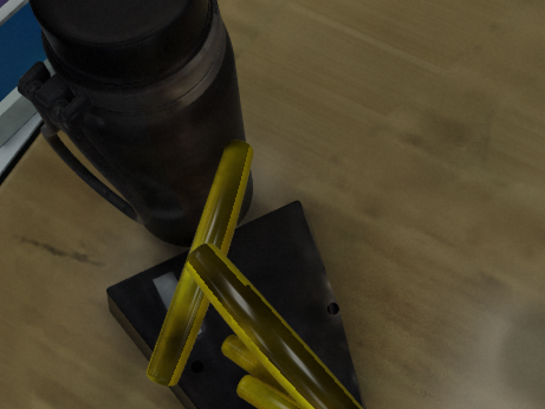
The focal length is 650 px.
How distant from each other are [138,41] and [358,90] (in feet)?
0.91

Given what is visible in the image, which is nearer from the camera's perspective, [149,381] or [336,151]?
[149,381]

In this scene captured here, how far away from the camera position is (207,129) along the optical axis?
30.1cm

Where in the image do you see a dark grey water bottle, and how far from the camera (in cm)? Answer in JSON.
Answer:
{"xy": [187, 134], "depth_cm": 29.2}

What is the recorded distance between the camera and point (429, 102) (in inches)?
18.87

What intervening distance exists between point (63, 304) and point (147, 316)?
0.08m

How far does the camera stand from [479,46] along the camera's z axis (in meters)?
0.49

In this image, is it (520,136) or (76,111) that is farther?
(520,136)

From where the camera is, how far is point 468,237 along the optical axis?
0.44 m

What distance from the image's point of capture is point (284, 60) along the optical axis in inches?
19.45

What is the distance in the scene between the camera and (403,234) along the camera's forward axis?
44.5 centimetres

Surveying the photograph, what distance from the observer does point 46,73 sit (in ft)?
0.89

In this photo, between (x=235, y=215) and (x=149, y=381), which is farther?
(x=149, y=381)

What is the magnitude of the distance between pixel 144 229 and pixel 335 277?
0.14 m

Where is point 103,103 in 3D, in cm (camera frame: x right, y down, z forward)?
(-6.9, -4.1, 26.2)

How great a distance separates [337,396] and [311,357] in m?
0.01

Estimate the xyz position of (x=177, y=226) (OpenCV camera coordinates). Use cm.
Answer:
(-5.8, 1.3, 40.0)

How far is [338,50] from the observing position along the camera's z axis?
49.6cm
